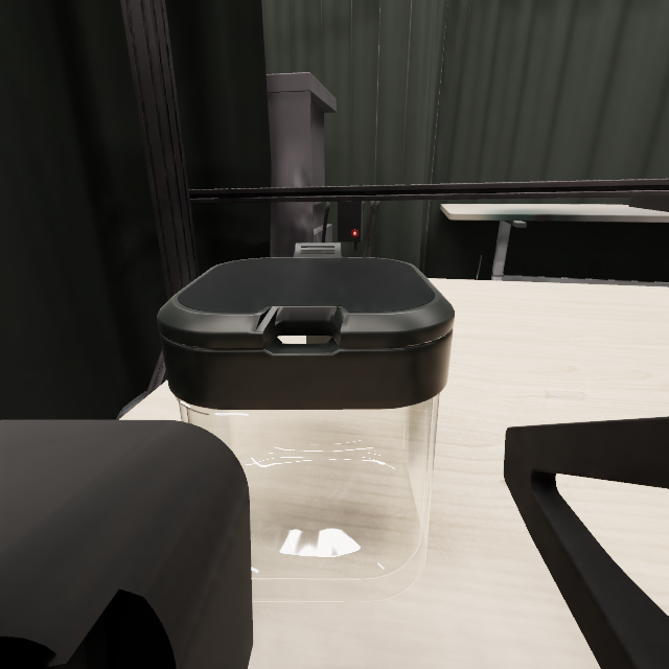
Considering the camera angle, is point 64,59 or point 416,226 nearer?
point 64,59

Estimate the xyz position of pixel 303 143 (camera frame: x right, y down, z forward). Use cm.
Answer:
(-10.2, -63.2, 134.6)

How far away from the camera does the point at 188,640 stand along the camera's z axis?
0.018 meters

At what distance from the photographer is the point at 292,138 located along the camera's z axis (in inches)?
53.03

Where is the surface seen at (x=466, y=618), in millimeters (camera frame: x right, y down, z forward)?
(37, 79, 114)

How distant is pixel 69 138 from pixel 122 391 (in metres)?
0.792

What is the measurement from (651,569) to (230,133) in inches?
57.79

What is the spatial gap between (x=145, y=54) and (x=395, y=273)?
127.9cm

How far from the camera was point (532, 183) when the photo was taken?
102.3 centimetres

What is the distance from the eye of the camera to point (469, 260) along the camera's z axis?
6.377 feet

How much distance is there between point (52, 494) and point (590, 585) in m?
0.089

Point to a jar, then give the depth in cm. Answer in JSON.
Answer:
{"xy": [298, 358], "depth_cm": 8.7}

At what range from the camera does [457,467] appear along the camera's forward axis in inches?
6.80

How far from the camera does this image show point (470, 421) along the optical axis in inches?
8.08

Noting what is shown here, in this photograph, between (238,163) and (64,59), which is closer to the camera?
(64,59)

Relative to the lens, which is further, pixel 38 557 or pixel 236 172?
pixel 236 172

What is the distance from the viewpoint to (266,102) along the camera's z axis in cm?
127.4

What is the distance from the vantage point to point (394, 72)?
1661 millimetres
